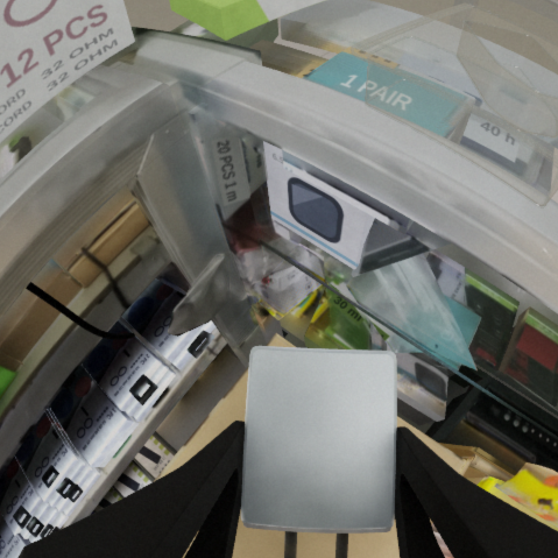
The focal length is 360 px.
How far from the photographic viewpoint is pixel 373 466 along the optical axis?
0.092m

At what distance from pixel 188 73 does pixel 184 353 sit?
41.7 cm

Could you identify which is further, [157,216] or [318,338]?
[318,338]

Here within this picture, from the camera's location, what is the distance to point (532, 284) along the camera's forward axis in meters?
0.119

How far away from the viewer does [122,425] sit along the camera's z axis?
455 mm

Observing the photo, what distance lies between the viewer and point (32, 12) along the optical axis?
0.414ft

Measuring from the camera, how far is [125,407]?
18.54 inches

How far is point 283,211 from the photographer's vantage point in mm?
325

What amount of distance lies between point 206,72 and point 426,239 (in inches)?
7.04

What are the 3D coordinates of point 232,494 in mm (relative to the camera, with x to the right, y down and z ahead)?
(-15, 59, 87)

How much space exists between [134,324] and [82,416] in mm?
168

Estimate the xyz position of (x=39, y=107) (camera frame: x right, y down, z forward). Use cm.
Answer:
(-14.9, -10.1, 16.8)

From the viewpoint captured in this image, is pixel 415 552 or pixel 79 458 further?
pixel 79 458

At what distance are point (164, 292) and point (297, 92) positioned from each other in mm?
444

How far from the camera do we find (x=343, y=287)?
563mm

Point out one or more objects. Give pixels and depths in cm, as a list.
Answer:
- clear plastic tray (477, 59): 12.7 cm
- wall charger adapter (316, 480): 9.2 cm

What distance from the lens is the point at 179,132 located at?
182mm

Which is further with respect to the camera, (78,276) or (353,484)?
(78,276)
